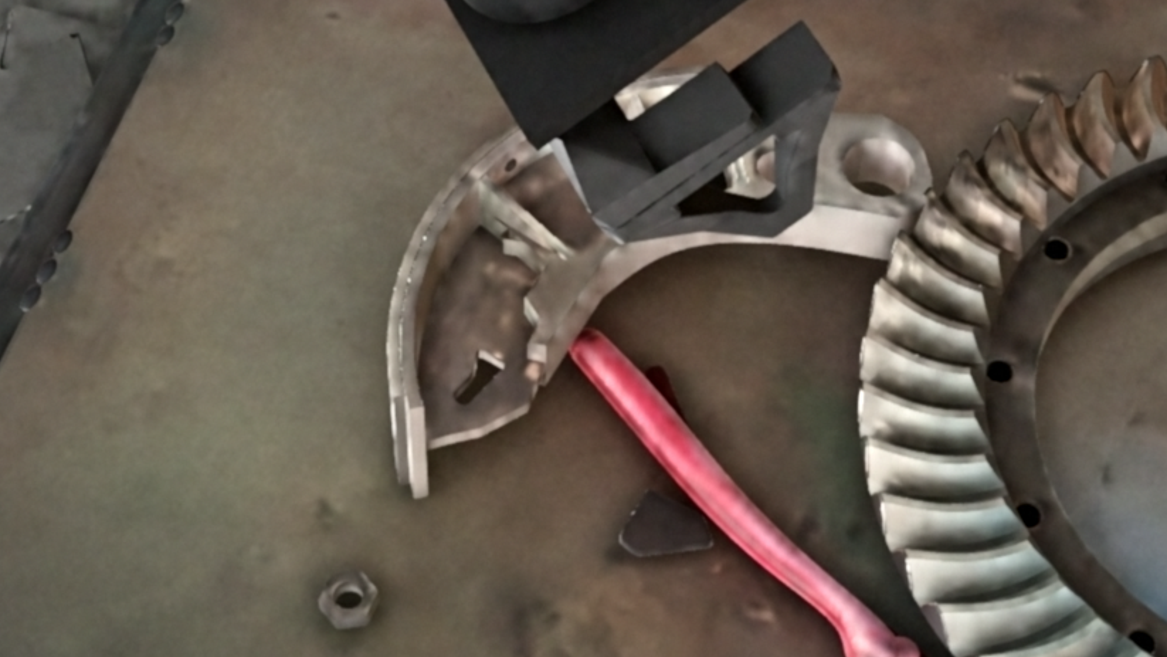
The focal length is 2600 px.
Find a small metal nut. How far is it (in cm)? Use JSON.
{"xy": [325, 602], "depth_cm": 77.6}
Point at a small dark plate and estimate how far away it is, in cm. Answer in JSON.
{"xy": [684, 524], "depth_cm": 79.3}
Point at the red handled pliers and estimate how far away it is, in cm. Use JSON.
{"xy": [674, 440], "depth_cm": 79.8}
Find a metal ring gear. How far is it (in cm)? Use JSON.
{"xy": [1041, 591], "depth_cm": 73.5}
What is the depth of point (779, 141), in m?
0.628
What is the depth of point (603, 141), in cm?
62.1
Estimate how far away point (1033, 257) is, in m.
0.817
